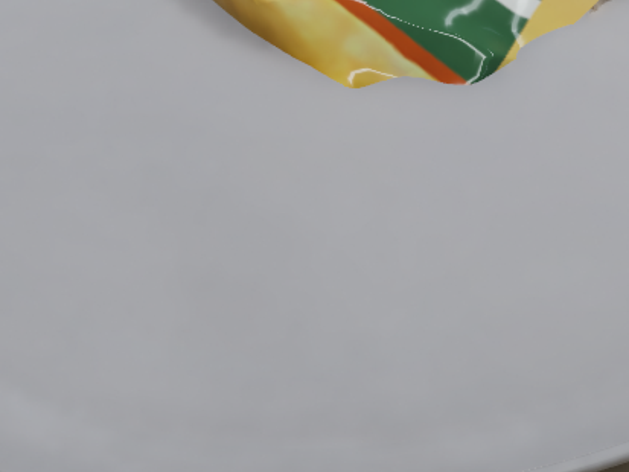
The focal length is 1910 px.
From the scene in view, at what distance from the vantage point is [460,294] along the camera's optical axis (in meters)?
0.332

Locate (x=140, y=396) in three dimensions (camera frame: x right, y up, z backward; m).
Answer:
(-0.029, -0.027, -0.325)

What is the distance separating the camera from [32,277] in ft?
1.154

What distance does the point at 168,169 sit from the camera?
36.8 cm

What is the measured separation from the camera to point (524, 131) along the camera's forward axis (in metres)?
0.361

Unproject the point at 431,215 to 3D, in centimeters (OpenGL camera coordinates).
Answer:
(2.1, 0.4, -34.7)

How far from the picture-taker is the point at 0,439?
318 millimetres

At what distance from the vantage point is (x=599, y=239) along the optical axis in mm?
337

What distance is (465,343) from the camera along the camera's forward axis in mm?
323

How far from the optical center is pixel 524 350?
12.59 inches

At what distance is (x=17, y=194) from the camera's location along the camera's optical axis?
37.1 cm
